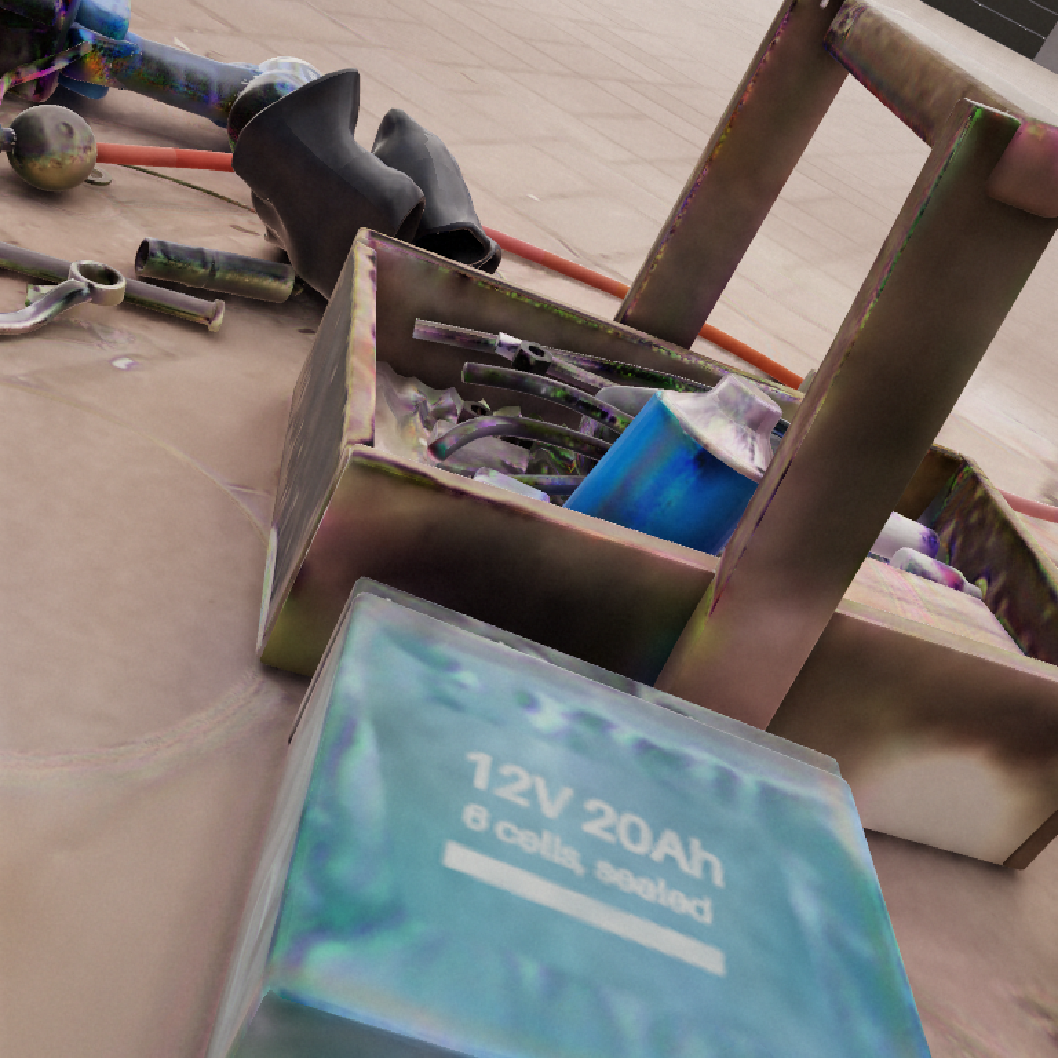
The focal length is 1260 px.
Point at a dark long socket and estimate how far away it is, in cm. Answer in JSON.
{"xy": [218, 263], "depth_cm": 68.2}
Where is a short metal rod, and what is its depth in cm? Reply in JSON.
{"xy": [205, 317], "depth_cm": 65.1}
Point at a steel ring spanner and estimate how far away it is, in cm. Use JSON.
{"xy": [94, 294], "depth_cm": 59.7}
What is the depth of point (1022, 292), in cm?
175.3
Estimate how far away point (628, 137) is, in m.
1.482
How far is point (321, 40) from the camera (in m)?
1.240
